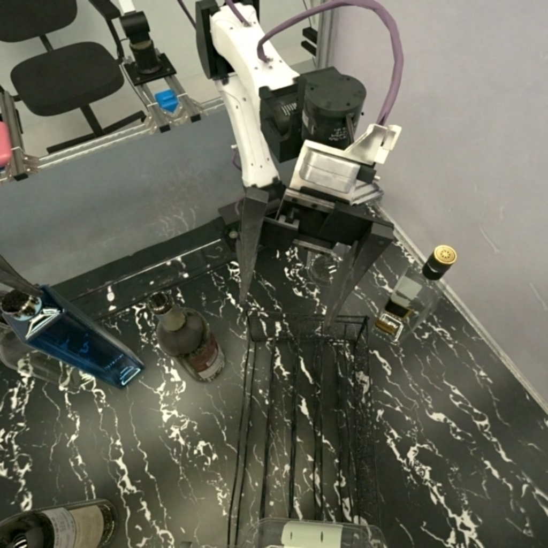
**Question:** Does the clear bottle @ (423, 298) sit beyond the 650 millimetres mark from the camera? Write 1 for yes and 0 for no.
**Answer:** 0

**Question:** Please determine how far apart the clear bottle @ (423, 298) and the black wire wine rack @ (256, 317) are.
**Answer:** About 260 millimetres.

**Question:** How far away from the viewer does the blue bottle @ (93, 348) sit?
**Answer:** About 495 millimetres.

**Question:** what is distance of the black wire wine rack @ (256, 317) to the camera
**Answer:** About 564 millimetres.

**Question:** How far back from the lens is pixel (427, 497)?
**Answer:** About 545 millimetres.

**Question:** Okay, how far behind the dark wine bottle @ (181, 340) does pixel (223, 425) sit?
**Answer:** About 136 millimetres.

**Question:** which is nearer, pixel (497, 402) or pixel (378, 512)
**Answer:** Pixel (378, 512).

